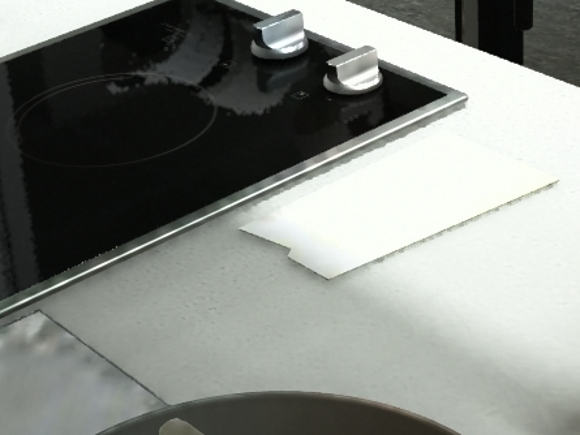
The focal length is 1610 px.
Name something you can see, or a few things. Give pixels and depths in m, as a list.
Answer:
- white paper (454, 184): 0.980 m
- hob knob (356, 68): 1.089 m

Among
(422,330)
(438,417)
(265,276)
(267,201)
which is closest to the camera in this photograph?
(438,417)

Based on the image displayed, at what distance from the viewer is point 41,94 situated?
44.29 inches

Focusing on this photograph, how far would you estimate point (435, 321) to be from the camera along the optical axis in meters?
0.857

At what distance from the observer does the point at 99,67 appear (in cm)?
115.8

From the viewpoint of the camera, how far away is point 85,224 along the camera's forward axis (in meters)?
0.961

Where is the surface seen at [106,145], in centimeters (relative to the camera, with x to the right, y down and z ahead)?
(-12.0, -4.7, 105.0)

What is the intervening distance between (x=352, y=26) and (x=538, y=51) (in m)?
2.083

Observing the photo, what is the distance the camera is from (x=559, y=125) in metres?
1.042

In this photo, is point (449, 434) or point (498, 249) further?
point (498, 249)

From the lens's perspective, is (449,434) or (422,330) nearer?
(449,434)

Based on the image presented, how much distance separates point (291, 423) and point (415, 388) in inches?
3.56

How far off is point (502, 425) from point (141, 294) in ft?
0.752

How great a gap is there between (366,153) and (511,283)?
0.178 m

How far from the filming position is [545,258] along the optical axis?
904 mm

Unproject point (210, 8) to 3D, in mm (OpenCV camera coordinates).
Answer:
(-61, -162, 1238)

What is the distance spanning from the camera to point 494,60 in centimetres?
113.5

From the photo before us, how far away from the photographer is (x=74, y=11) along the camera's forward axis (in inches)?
50.03
